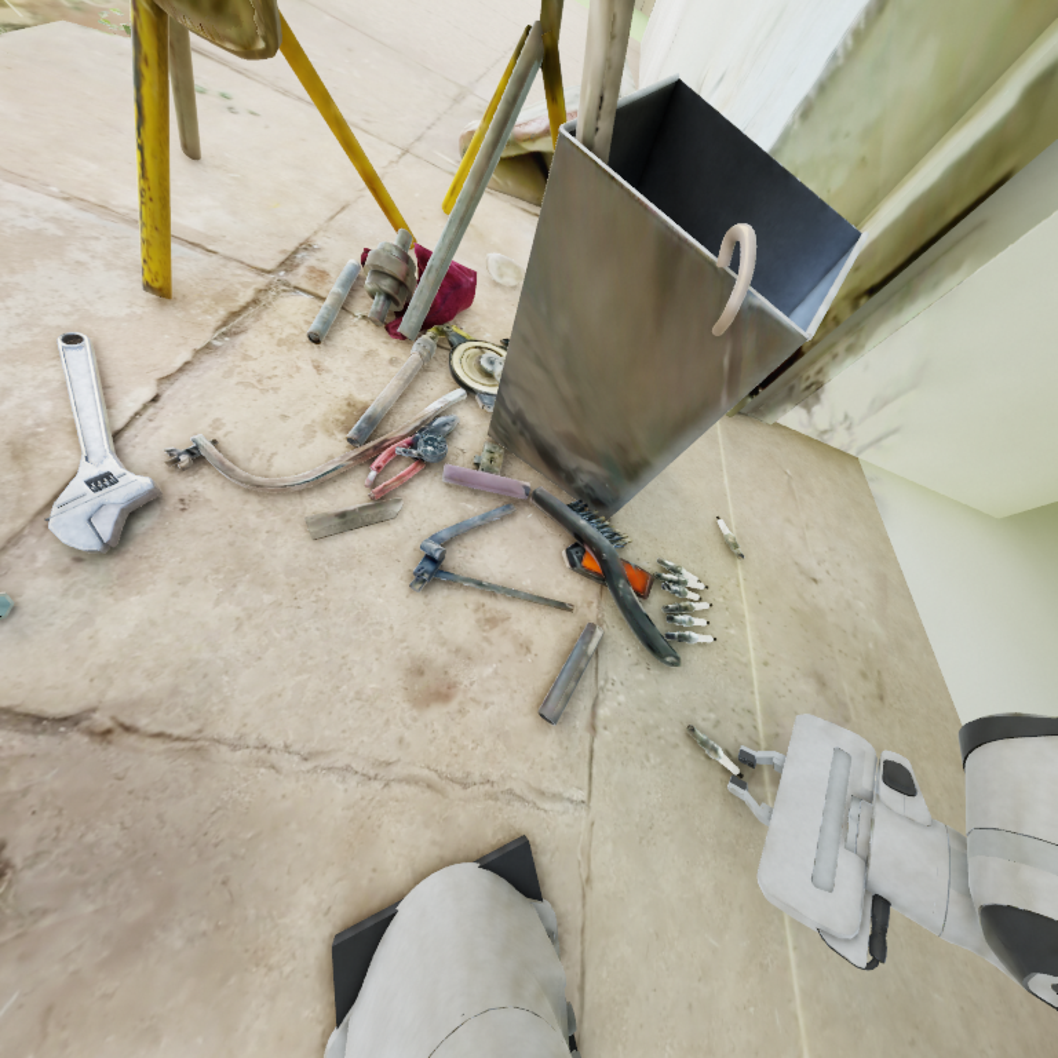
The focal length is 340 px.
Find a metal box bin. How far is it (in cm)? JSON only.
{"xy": [664, 266], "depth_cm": 25.6}
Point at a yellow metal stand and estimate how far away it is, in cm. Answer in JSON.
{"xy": [156, 32], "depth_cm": 36.3}
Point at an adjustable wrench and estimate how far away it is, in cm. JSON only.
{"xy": [91, 510], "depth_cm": 33.6}
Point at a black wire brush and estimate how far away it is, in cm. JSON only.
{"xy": [579, 529], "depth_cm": 48.4}
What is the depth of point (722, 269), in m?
0.238
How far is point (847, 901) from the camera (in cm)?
30.9
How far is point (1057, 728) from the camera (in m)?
0.260
